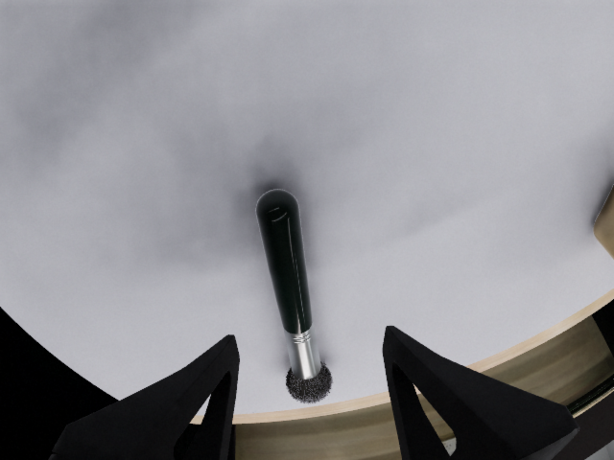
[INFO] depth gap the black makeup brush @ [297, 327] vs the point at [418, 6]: 6.7 cm
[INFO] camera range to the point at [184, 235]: 13.0 cm
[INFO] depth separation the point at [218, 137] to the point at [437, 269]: 4.6 cm
